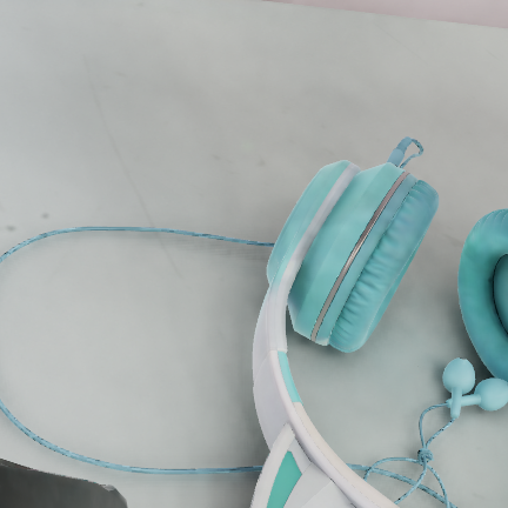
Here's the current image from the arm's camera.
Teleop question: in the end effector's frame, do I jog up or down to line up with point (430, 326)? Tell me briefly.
Go down.
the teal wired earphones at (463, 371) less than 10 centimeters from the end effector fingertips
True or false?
False
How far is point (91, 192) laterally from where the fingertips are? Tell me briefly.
Roughly 12 centimeters to the left for point (91, 192).
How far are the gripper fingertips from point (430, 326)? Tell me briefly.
It measures 36 centimeters.
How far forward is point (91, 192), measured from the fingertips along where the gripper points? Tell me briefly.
35 centimeters along the approach axis.
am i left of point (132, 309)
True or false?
False
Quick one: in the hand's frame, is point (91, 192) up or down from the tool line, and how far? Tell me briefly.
It's 9 centimeters down.
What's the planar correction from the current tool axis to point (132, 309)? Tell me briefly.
Go 9 centimeters to the left and 12 centimeters down.
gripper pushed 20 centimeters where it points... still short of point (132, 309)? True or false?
True
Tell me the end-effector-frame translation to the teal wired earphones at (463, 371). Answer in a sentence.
The gripper should go 6 centimeters to the right, 15 centimeters down and 29 centimeters forward.
